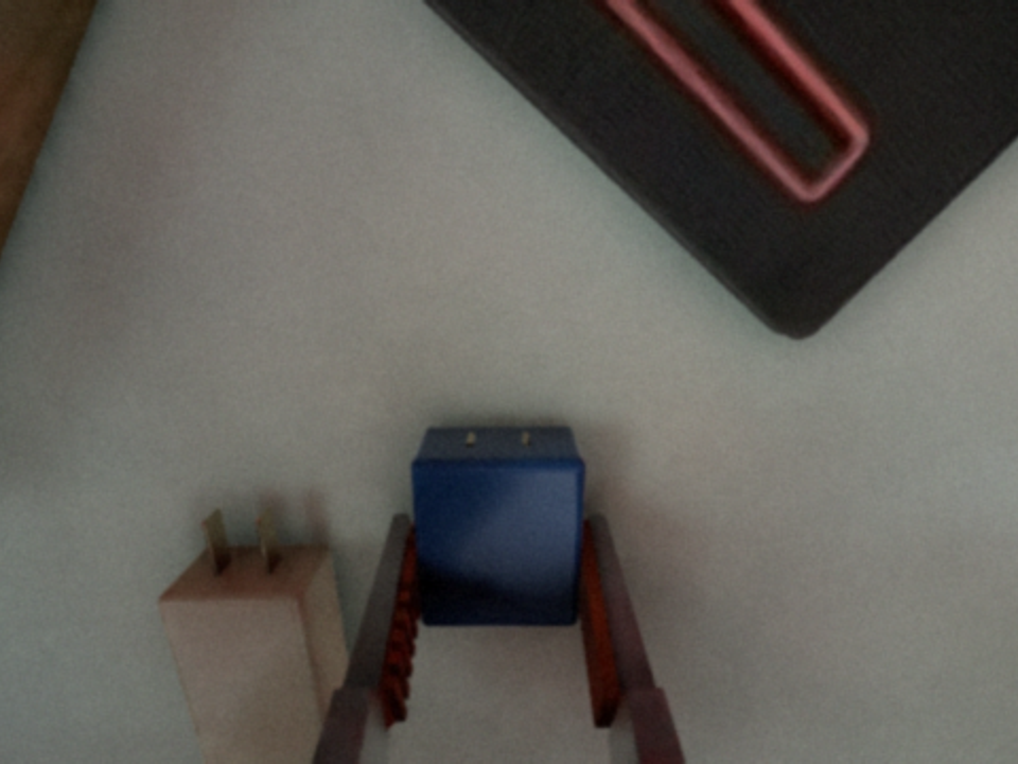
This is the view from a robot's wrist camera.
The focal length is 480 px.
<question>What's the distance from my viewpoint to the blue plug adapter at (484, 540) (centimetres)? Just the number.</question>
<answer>10.4</answer>
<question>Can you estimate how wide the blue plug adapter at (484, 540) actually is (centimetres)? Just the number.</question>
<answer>3.6</answer>
